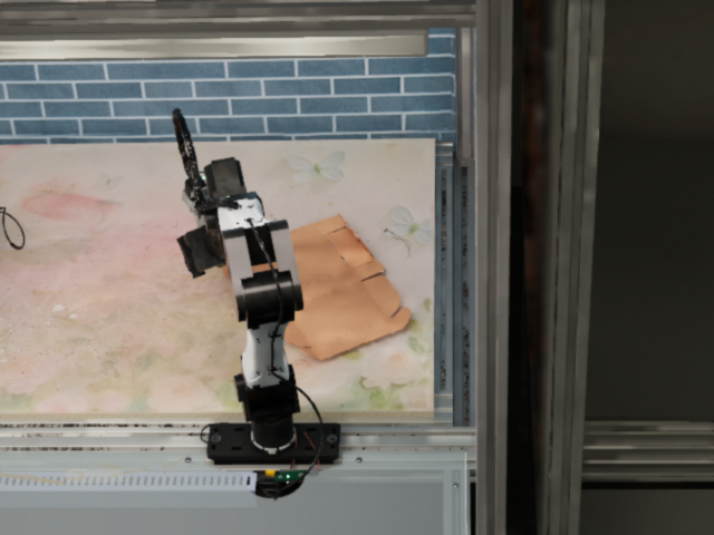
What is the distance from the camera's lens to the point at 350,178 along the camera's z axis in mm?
3454

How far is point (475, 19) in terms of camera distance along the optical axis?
2.139 metres

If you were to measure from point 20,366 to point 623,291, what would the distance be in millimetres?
984

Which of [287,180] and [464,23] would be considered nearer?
[464,23]

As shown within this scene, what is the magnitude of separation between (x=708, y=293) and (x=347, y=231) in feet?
2.032

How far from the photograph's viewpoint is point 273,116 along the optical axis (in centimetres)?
352.5

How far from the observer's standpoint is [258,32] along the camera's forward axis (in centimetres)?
213.1

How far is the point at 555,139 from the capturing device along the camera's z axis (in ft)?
7.439

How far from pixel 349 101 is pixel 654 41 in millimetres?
549

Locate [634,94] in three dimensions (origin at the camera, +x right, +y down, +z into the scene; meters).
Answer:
(0.493, -0.309, 3.473)

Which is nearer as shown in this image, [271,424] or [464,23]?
[464,23]

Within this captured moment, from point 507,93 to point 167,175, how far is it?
1.408m

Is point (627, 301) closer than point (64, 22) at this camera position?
No

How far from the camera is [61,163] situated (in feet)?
11.560

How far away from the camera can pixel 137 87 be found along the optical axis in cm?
349.4

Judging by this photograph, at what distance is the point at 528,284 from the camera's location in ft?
10.567

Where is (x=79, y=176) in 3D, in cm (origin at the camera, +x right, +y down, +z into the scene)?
(-49.6, -16.3, 349.1)

